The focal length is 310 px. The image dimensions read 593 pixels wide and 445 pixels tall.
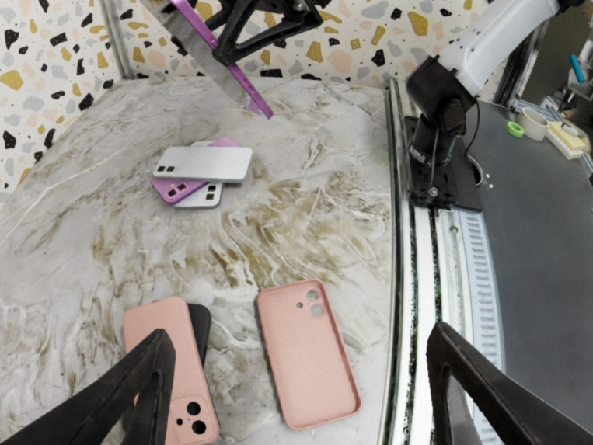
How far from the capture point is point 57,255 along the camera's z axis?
352 millimetres

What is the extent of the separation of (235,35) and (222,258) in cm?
25.1

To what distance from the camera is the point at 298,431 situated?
0.785ft

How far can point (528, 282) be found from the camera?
32.9 cm

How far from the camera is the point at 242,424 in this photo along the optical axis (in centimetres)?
24.2

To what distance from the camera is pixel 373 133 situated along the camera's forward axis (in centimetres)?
51.0

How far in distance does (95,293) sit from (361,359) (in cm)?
32.2

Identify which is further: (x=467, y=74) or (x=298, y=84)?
(x=298, y=84)

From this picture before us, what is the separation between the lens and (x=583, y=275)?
0.327 meters

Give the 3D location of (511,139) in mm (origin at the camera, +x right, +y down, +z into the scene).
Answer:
(464, -179, 531)

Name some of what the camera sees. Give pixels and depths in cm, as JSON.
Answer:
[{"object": "yellow flat box", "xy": [577, 145], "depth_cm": 49.4}, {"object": "phone", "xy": [221, 158], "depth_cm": 43.4}]

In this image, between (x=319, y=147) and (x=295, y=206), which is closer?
(x=295, y=206)

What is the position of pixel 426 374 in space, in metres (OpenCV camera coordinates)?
(0.134, 0.157, 0.269)

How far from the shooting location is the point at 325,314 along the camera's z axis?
31.1cm

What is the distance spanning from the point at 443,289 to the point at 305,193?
22.1 centimetres

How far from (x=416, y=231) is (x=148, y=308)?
33.5 cm

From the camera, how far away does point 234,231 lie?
38.1 cm
